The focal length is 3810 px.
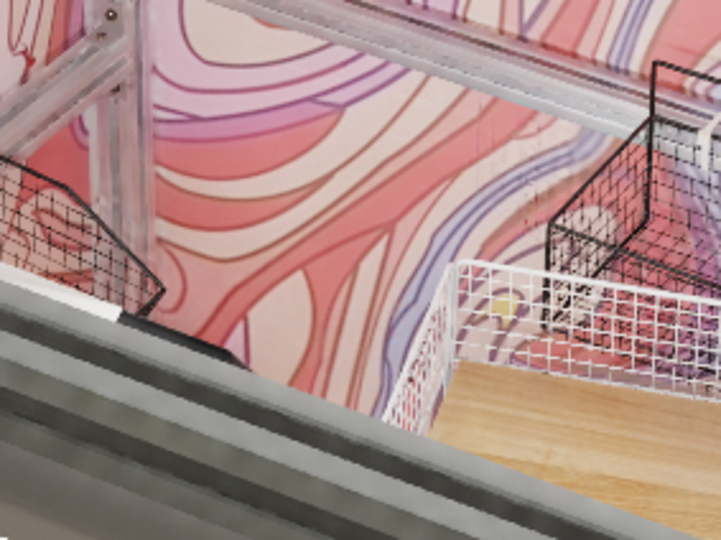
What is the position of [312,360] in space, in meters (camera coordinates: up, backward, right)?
(-0.067, -2.813, -0.036)

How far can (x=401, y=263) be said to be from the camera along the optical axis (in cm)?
272.2

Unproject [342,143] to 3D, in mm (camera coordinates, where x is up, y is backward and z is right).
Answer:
(89, -2694, -13)

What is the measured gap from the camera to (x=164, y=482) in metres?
1.34

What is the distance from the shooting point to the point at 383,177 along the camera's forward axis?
2690mm

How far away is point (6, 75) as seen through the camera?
263.2cm

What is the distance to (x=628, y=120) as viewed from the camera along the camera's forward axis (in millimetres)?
2504

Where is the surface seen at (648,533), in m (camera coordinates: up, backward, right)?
(-0.088, -1.270, 0.096)

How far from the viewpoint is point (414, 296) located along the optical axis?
2731 millimetres

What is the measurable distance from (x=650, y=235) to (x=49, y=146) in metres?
0.44

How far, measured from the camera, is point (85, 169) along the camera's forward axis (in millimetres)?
2770

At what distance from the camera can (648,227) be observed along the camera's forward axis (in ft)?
8.50

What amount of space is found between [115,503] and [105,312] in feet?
0.46

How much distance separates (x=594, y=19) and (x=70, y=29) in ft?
1.29

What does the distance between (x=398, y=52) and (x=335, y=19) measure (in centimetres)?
5.1

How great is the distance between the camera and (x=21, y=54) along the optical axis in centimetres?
264.1
